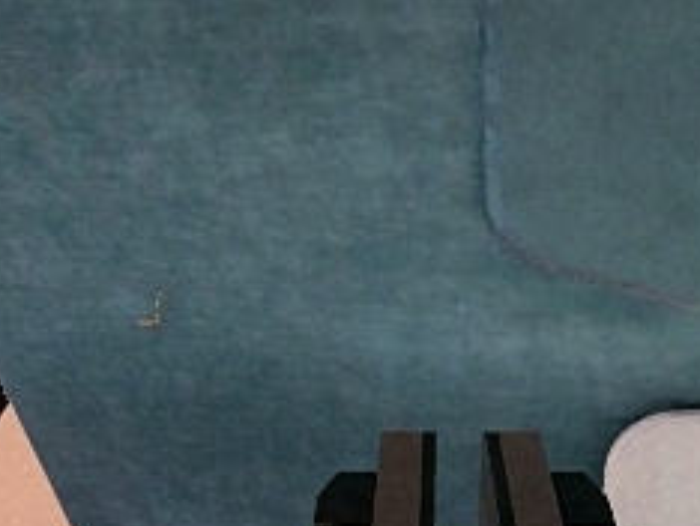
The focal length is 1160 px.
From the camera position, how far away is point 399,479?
0.426ft

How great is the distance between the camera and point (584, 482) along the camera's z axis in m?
0.14

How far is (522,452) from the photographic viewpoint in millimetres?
134

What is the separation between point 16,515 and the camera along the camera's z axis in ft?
5.82
